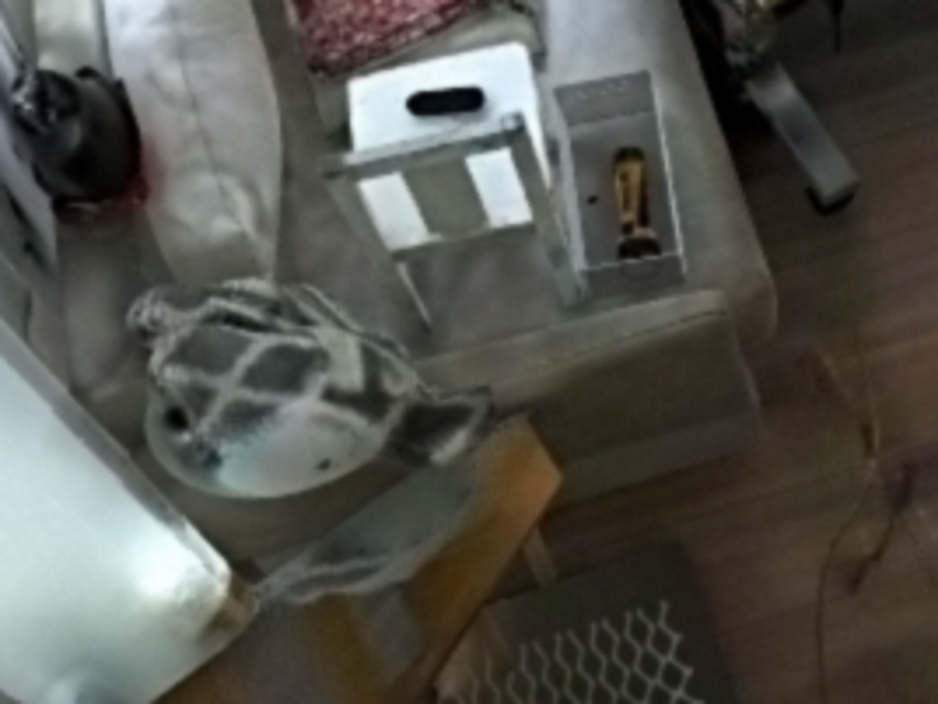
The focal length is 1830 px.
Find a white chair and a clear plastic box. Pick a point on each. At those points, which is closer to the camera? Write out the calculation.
White chair: pixel (460, 169), depth ≈ 235.8 cm
Clear plastic box: pixel (614, 103), depth ≈ 278.0 cm
Comparison: 235.8 < 278.0
Closer to the camera: white chair
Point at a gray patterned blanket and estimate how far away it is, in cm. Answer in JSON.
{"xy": [316, 387], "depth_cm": 230.1}
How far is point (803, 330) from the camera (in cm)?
308.0
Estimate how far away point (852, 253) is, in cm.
313.9
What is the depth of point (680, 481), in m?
2.98
